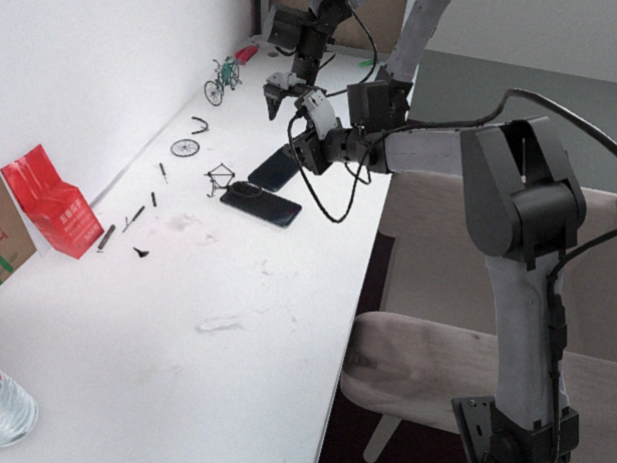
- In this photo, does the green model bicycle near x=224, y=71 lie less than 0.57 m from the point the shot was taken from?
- no
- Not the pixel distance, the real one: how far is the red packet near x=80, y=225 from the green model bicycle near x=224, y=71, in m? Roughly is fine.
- around 0.58 m
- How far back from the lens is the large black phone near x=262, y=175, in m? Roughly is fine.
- around 0.95 m
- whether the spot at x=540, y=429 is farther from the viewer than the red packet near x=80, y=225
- no
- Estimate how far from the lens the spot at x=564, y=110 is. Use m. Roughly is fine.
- around 0.29 m
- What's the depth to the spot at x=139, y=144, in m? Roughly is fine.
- around 0.99 m
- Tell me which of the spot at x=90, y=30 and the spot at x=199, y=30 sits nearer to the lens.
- the spot at x=90, y=30
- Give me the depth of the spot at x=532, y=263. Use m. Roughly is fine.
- around 0.40 m
